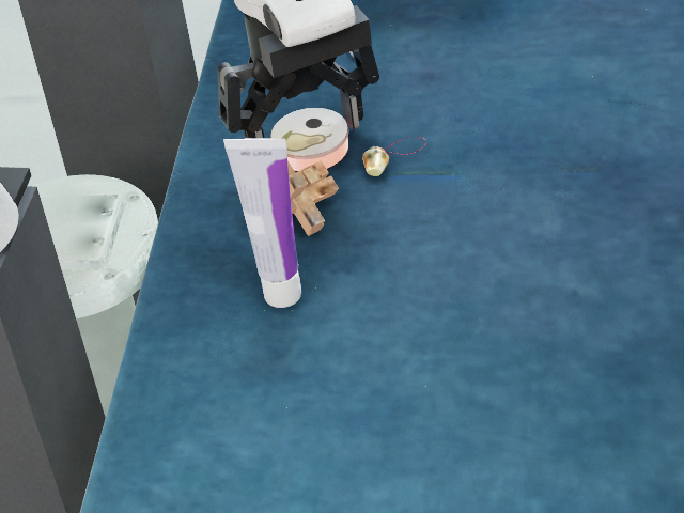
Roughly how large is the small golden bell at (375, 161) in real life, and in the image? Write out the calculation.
Real size ≈ 2.5 cm
Opposite edges: (369, 148), (382, 173)
Apparent size = √((382 − 369)² + (173 − 148)²) = 28 px
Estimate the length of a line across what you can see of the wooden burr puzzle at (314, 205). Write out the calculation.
Real size ≈ 5.8 cm
Opposite edges: (311, 164), (317, 230)
Apparent size = √((317 − 311)² + (230 − 164)²) = 66 px
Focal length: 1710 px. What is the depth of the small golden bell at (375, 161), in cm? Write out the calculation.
Distance from the camera = focal length × real size ÷ apparent size = 1710 × 2.5 ÷ 28 = 152.7 cm
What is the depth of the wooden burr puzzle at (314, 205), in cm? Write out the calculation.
Distance from the camera = focal length × real size ÷ apparent size = 1710 × 5.8 ÷ 66 = 150.3 cm
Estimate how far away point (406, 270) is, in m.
1.45
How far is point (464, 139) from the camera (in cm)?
157.5
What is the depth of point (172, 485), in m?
1.30
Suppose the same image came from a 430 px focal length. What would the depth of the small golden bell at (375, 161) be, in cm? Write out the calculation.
Distance from the camera = focal length × real size ÷ apparent size = 430 × 2.5 ÷ 28 = 38.4 cm
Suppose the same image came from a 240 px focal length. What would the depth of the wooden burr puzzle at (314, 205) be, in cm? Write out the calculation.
Distance from the camera = focal length × real size ÷ apparent size = 240 × 5.8 ÷ 66 = 21.1 cm
